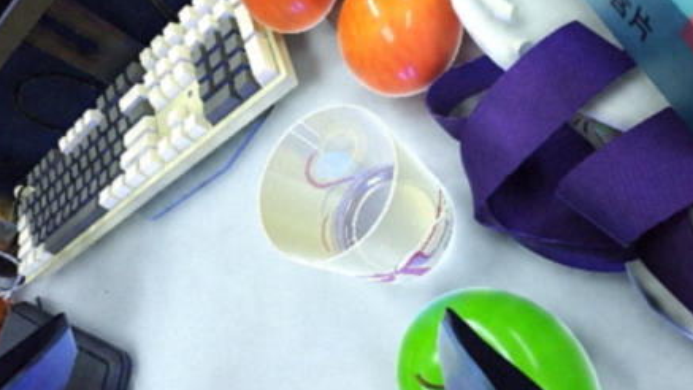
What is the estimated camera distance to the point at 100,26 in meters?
0.380

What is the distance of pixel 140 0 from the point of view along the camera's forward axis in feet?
1.348

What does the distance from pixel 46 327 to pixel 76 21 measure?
39.0cm

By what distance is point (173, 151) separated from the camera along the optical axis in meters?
0.349

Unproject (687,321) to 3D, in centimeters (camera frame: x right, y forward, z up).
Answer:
(13.2, 16.7, -5.0)

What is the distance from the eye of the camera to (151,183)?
368mm

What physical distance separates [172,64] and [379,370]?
311mm

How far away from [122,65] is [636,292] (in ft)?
1.543

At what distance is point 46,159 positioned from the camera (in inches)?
18.41

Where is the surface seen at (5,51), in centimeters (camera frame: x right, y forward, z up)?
(-24.5, 27.7, 10.3)

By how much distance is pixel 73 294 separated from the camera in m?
0.454

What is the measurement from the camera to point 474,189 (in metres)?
0.206

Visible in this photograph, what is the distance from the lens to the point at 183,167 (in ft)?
1.183

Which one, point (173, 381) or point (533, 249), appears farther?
point (173, 381)

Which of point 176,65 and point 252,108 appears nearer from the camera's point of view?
point 252,108

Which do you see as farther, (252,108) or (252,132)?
(252,132)

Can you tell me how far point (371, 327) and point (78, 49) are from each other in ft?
1.309

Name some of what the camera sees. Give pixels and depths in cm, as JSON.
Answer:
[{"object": "clear cup", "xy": [344, 200], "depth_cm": 27.4}]
